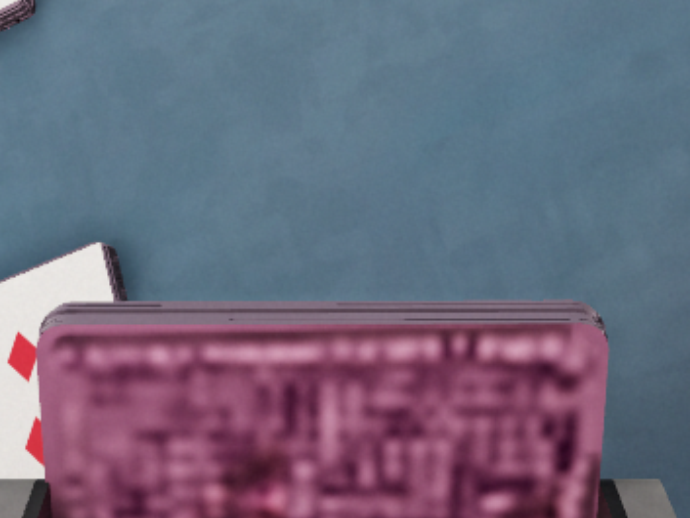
The point at (202, 376) is at a depth of 15 centimetres.
From the lens, the point at (190, 391) is about 15 centimetres away.
The point at (518, 456) sits 16 centimetres from the camera.
Measured from the camera, the point at (472, 346) is 15 centimetres away.
The camera sees the point at (515, 454) at a depth of 16 centimetres.
The distance from the camera to the point at (522, 413) is 16 centimetres.
The real-world distance between the point at (522, 413) and the point at (556, 315) is approximately 1 centimetre.
From the point at (202, 376) to the point at (518, 456) it is 3 centimetres.
